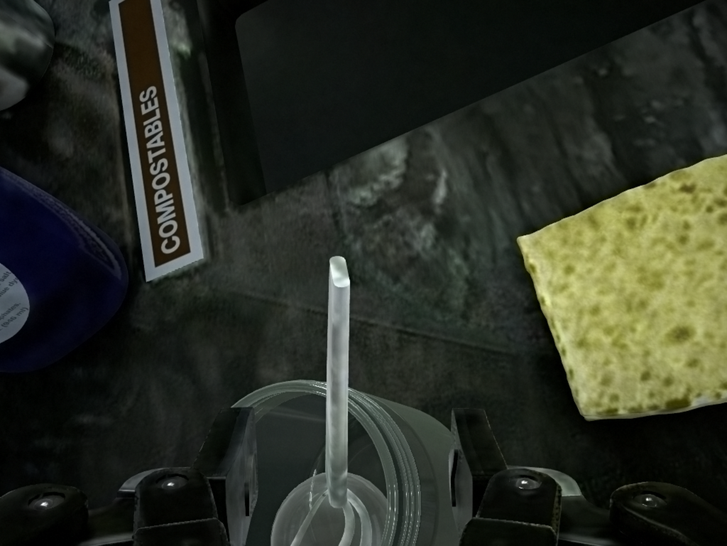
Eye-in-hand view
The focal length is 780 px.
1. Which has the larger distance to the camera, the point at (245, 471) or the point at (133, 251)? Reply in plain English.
The point at (133, 251), by depth.
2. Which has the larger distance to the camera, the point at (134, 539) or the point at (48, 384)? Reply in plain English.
The point at (48, 384), by depth.
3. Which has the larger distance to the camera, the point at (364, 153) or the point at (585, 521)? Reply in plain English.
The point at (364, 153), by depth.
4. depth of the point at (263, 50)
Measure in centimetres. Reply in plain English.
65.4 cm.
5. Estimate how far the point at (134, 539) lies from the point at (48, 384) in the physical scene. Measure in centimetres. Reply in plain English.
Straight line: 32.1 cm.
